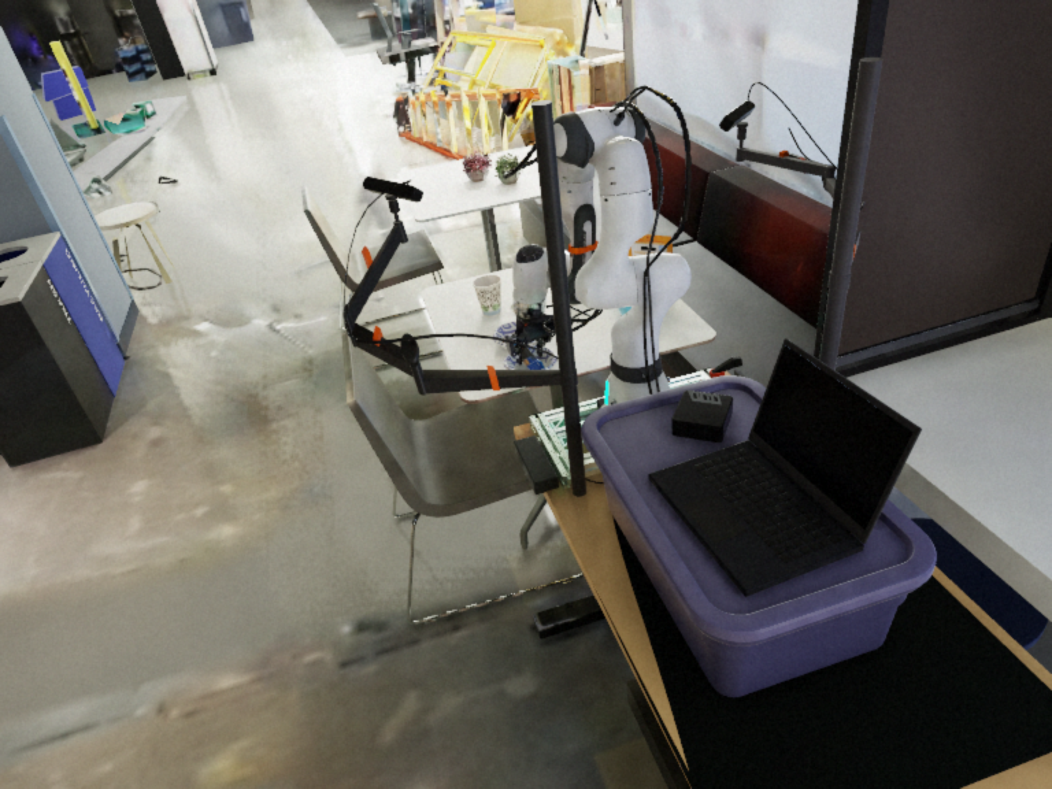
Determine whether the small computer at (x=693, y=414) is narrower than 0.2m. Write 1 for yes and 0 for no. 1
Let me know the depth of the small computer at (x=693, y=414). 1.40m
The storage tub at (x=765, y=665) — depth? 1.12m
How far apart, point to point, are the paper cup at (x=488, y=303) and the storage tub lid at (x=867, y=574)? 1.47m
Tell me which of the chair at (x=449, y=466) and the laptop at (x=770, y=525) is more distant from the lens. the chair
